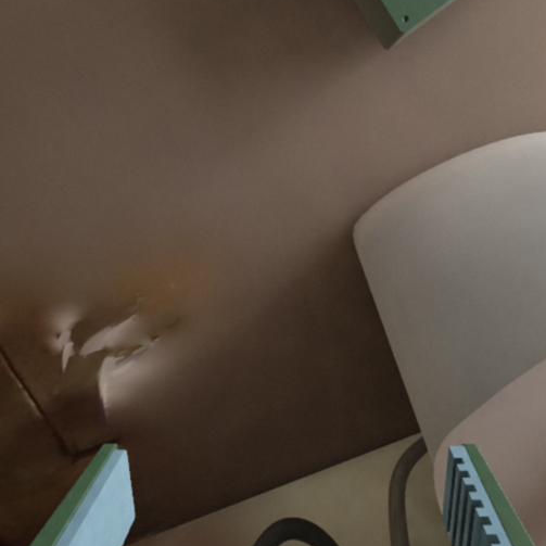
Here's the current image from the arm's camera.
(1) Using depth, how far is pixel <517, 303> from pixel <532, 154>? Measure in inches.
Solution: 19.9
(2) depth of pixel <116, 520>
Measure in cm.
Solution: 11.4
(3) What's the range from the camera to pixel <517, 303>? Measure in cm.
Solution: 39.2
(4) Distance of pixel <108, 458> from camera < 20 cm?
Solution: Yes.
